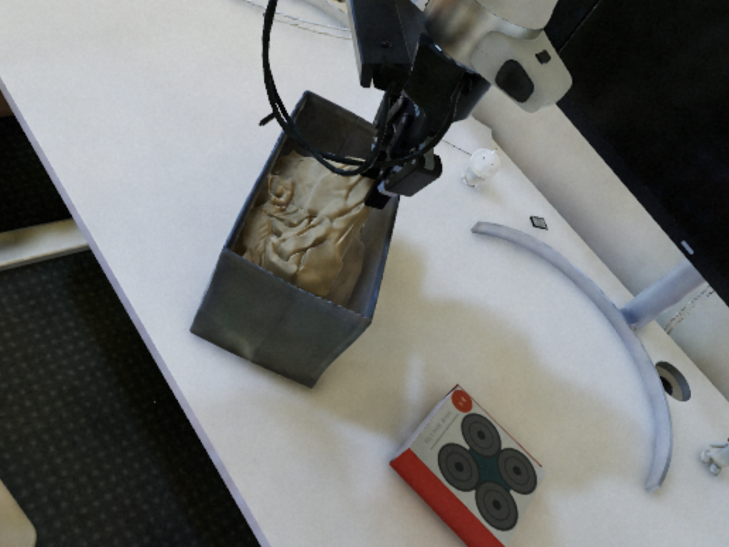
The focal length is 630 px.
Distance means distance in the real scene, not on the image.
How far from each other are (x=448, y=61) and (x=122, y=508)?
44.14 inches

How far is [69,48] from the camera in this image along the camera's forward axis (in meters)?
0.783

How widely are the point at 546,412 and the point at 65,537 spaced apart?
931 mm

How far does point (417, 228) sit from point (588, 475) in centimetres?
37.8

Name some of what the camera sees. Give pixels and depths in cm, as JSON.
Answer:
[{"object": "small white figurine", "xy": [479, 170], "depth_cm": 96.5}, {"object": "grey box", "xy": [239, 291], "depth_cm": 56.9}, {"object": "desk toy", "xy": [728, 455], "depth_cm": 82.7}]

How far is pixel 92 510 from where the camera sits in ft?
3.986

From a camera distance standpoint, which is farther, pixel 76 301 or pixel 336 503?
pixel 76 301

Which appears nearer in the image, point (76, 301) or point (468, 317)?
point (468, 317)

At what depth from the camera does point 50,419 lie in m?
1.276

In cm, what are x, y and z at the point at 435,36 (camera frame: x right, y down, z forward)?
(5.5, -18.4, 48.5)

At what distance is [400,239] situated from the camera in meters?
0.850

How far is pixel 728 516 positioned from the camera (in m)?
0.817

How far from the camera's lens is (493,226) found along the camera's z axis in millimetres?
929

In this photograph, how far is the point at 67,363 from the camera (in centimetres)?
135.7

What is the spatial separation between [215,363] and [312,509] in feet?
0.544

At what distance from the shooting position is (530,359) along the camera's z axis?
2.706 ft

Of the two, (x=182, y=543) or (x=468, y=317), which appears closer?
(x=468, y=317)

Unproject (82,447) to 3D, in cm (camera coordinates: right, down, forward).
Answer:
(-57.6, 35.5, 127.3)
